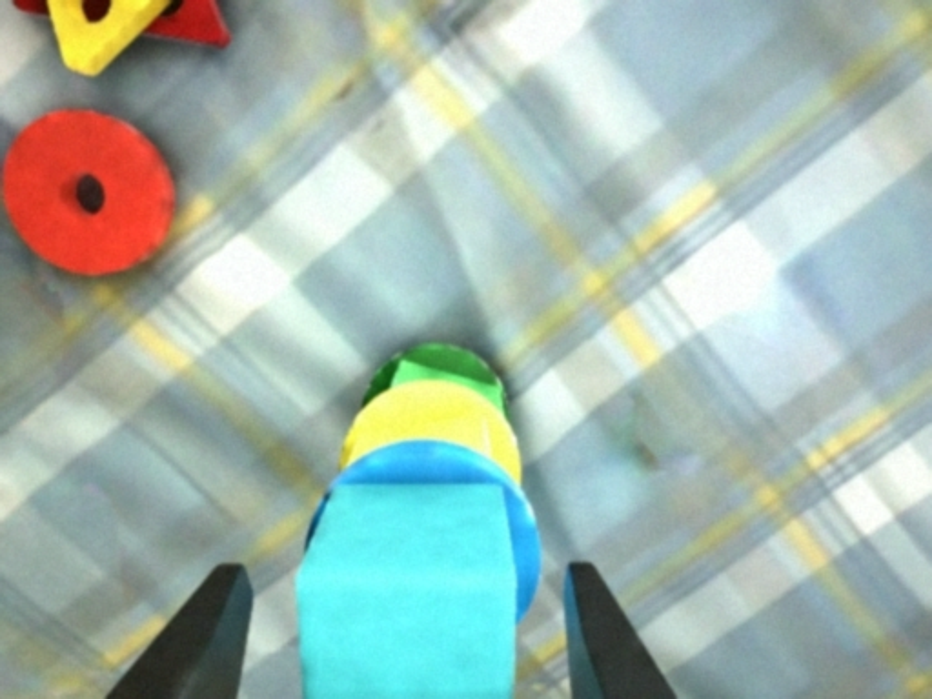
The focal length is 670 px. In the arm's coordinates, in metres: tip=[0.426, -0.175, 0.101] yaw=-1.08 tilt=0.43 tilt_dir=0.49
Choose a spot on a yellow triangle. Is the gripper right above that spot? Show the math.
Yellow triangle: at (86, 42)
Where the gripper would land: (411, 552)
Gap right in the picture ≈ -0.085 m
Gap up in the picture ≈ 0.101 m
Picture right, in the arm's axes = (cos(yaw), sin(yaw)) = (cos(-1.08), sin(-1.08)) = (0.471, -0.882)
Picture up, in the arm's axes = (-sin(yaw), cos(yaw)) = (0.882, 0.471)
Move = gap right × picture right + gap up × picture up = -0.085 × (0.471, -0.882) + 0.101 × (0.882, 0.471) = (0.049, 0.123) m
Goal = tip + move = (0.426, -0.175) + (0.049, 0.123) = (0.475, -0.052) m
Distance to move = √(0.049² + 0.123²) = 0.132 m
Lined up (within 0.02 m)? 0.132 ≥ 0.02, so no
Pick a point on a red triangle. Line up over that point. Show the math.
Red triangle: at (201, 19)
Where the gripper would land: (411, 552)
Gap right in the picture ≈ -0.059 m
Gap up in the picture ≈ 0.109 m
Picture right, in the arm's axes = (cos(yaw), sin(yaw)) = (cos(-1.08), sin(-1.08)) = (0.471, -0.882)
Picture up, in the arm's axes = (-sin(yaw), cos(yaw)) = (0.882, 0.471)
Move = gap right × picture right + gap up × picture up = -0.059 × (0.471, -0.882) + 0.109 × (0.882, 0.471) = (0.068, 0.103) m
Goal = tip + move = (0.426, -0.175) + (0.068, 0.103) = (0.494, -0.072) m
Distance to move = √(0.068² + 0.103²) = 0.123 m
Already lined up (within 0.02 m)? 0.123 ≥ 0.02, so no
